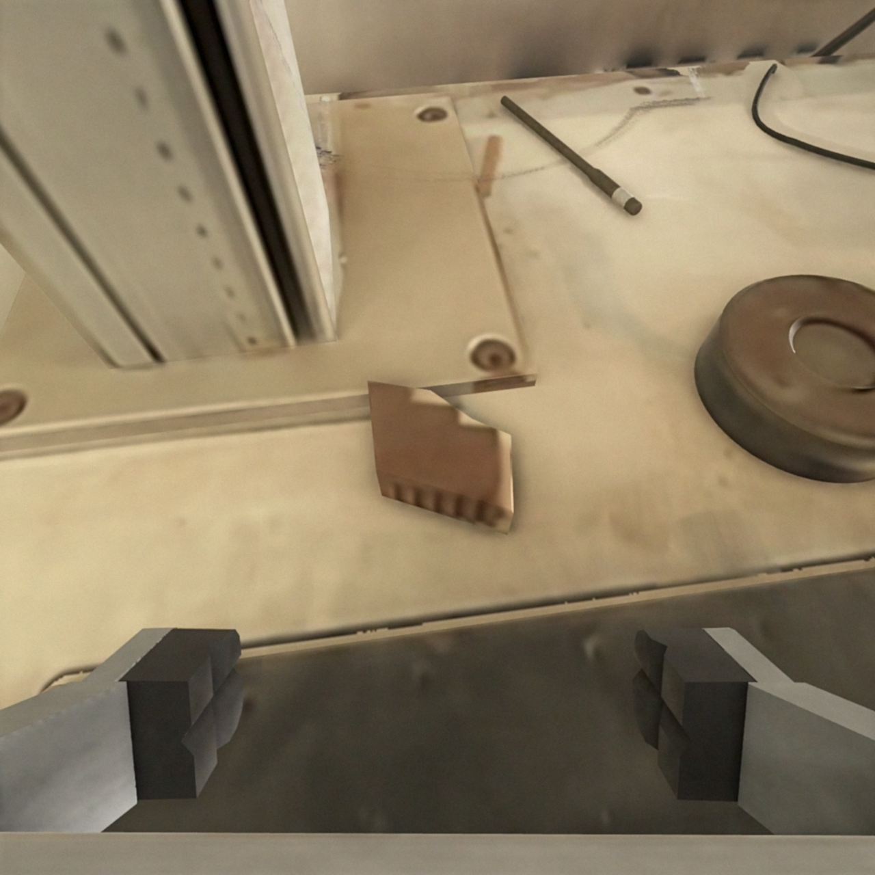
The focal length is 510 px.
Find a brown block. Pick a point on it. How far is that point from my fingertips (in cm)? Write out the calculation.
Where the fingertips would meet: pixel (437, 662), depth ~ 8.8 cm
Brown block: pixel (461, 485), depth ~ 13.6 cm
Forward = object depth - fingertip depth = 13.6 - 8.8 = 4.8 cm
Right of the fingertips ~ 0.6 cm
Down from the fingertips ~ -2.6 cm
Distance = sqrt(forward**2 + right**2 + down**2) = sqrt(4.8**2 + 0.6**2 + (-2.6)**2) = 5.5 cm
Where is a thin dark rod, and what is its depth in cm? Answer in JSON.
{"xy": [611, 185], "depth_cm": 22.4}
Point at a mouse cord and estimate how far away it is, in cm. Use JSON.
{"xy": [809, 146], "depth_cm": 24.3}
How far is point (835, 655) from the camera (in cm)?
12.3
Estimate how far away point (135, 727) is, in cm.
6.9
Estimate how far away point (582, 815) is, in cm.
10.7
